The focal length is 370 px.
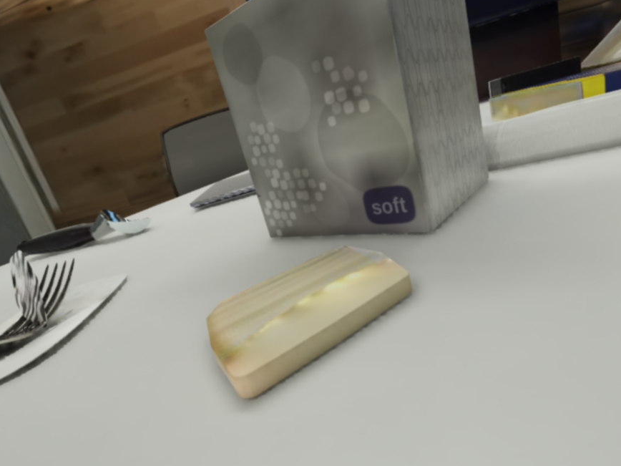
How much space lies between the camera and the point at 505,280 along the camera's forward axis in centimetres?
11.5

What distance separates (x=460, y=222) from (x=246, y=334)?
12.1cm

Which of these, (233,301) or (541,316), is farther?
(233,301)

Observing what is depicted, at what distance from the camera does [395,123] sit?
0.545 ft

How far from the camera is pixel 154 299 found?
19.5cm

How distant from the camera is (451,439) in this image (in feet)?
0.218

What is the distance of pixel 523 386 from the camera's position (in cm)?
7.3

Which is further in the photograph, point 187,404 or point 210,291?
point 210,291

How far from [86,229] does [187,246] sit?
0.235 m

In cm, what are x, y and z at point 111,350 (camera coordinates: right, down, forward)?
(-7.8, 4.6, 14.9)

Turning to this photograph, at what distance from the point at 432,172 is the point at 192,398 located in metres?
0.140

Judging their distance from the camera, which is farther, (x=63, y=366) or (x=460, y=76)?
(x=460, y=76)

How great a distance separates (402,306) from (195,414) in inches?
2.65

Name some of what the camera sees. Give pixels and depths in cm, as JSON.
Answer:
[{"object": "gray tissue box", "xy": [339, 90], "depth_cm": 17.8}, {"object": "pale yellow slab", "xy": [252, 353], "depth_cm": 10.1}, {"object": "metal fork", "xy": [33, 328], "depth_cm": 19.2}, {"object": "black handled utensil", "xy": [69, 235], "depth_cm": 46.4}, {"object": "laptop", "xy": [245, 188], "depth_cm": 52.3}]

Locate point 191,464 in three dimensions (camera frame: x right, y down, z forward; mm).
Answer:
(-25, 50, 80)

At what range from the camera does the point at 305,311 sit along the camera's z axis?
11.6 cm

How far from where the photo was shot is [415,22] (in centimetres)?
16.8

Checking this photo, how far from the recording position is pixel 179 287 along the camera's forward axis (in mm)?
204
